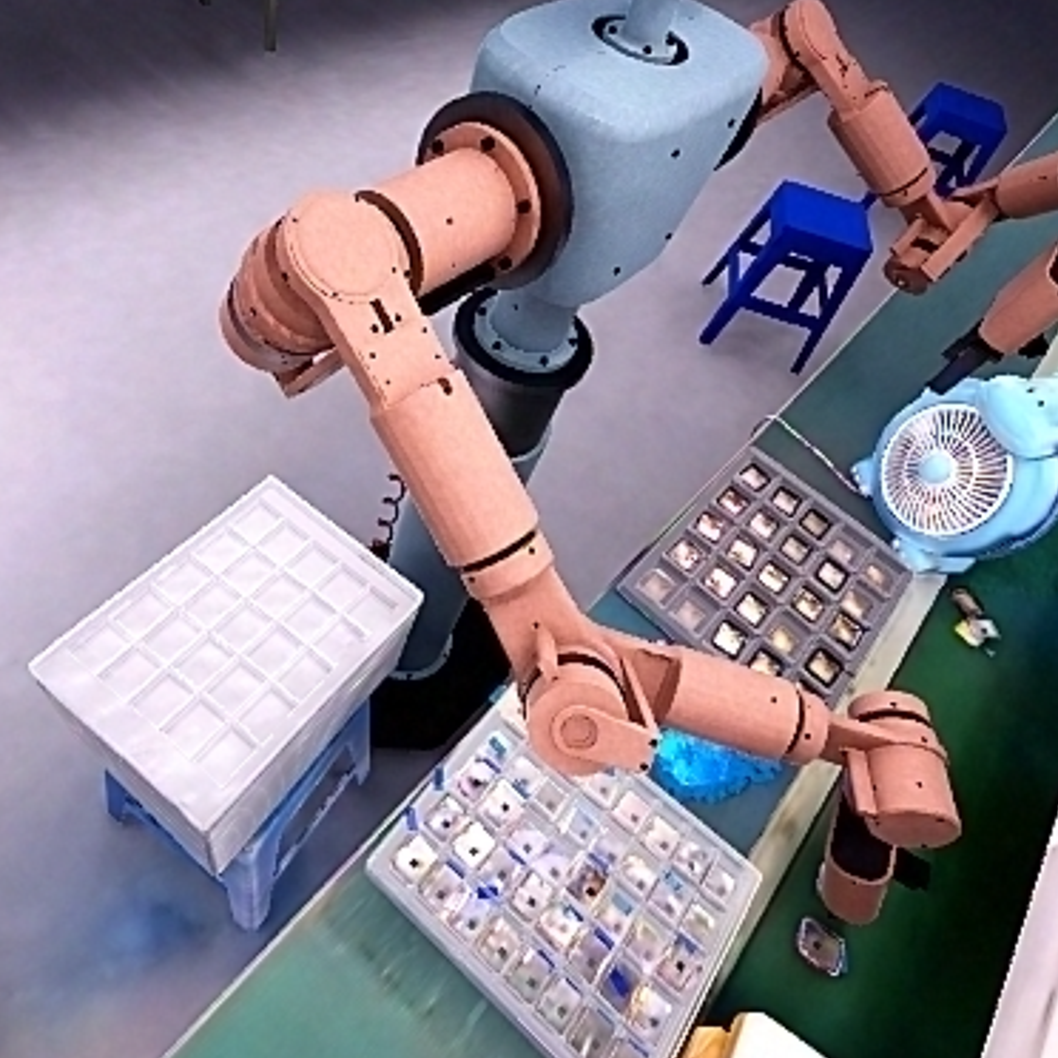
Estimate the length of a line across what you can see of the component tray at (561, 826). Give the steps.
Real span ≈ 27.1 cm
Edges: (498, 998), (668, 794)
Apparent span = √((668 − 498)² + (998 − 794)²) = 266 px
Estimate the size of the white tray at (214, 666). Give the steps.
Real span ≈ 39.3 cm
Edges: (116, 751), (332, 520)
Apparent span = √((332 − 116)² + (751 − 520)²) = 316 px
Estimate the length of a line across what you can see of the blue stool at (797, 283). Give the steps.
Real span ≈ 41.4 cm
Edges: (732, 244), (838, 308)
Apparent span = √((838 − 732)² + (308 − 244)²) = 124 px
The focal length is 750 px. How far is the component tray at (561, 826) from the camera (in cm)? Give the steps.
Distance from the camera = focal length × real span ÷ apparent span = 750 × 27.1 ÷ 266 = 76.4 cm
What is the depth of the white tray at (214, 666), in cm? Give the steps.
Distance from the camera = focal length × real span ÷ apparent span = 750 × 39.3 ÷ 316 = 93.3 cm
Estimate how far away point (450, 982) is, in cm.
72.4
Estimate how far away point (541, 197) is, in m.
0.62
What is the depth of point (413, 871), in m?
0.74
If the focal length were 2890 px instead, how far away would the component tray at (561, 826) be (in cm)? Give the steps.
Distance from the camera = focal length × real span ÷ apparent span = 2890 × 27.1 ÷ 266 = 294.4 cm
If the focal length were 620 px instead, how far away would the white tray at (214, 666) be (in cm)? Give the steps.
Distance from the camera = focal length × real span ÷ apparent span = 620 × 39.3 ÷ 316 = 77.1 cm
